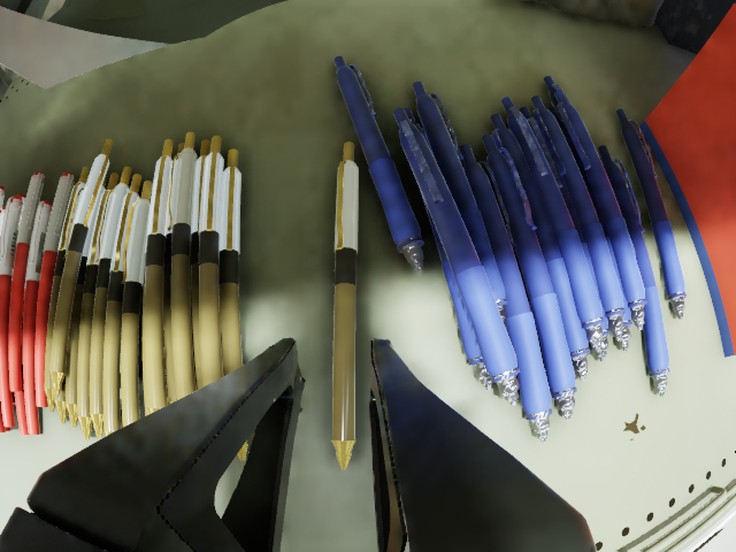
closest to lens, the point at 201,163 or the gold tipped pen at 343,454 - The gold tipped pen at 343,454
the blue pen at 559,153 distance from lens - 6.3 inches
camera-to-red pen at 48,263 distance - 5.7 inches
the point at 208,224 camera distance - 5.6 inches
